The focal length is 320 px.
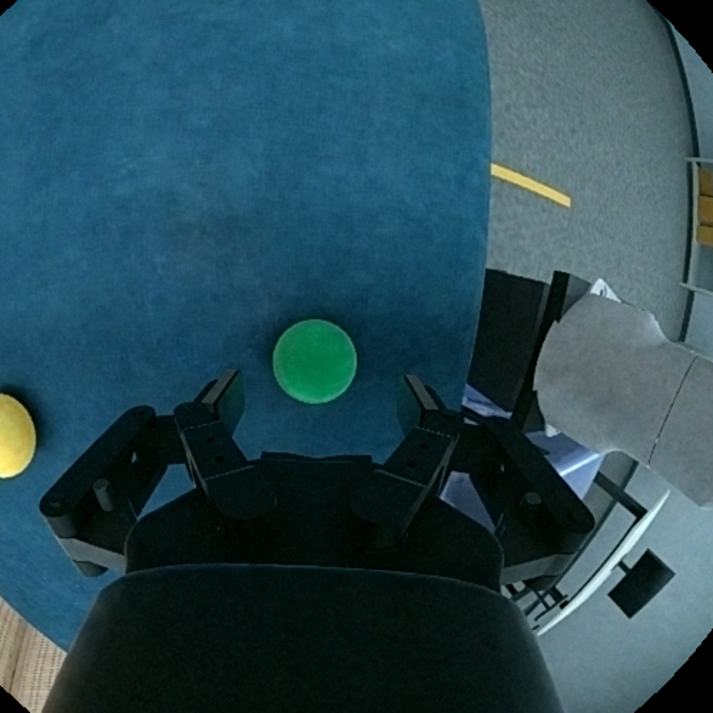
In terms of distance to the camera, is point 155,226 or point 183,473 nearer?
point 155,226

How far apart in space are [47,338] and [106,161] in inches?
5.04

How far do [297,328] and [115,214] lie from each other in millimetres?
139

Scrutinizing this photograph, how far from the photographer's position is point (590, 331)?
24.7 cm

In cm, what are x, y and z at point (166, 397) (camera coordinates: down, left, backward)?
(2.9, 13.2, -19.9)

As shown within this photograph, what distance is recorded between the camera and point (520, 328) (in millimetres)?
308

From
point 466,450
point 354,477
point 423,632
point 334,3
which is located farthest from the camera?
point 334,3

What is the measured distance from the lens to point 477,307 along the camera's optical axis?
25.5 cm

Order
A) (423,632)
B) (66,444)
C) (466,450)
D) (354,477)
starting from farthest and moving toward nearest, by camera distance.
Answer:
(66,444)
(466,450)
(354,477)
(423,632)

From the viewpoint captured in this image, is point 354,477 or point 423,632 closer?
point 423,632

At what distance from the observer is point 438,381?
0.880 feet

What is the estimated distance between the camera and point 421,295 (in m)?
0.235

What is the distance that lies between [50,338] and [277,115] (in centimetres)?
21.5

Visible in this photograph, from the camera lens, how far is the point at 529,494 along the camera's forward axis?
2.76 inches

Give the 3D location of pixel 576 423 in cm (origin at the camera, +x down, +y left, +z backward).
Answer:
(6.5, -21.7, -26.5)

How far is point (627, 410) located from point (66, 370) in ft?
1.418

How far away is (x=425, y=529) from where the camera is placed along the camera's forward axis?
0.204 feet

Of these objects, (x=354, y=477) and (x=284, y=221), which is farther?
(x=284, y=221)

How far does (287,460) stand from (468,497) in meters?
0.524

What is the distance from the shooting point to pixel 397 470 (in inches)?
2.87

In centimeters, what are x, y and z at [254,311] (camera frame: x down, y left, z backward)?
(-2.9, 6.5, -20.0)

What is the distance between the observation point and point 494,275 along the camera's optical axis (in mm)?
345

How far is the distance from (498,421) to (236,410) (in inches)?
4.22
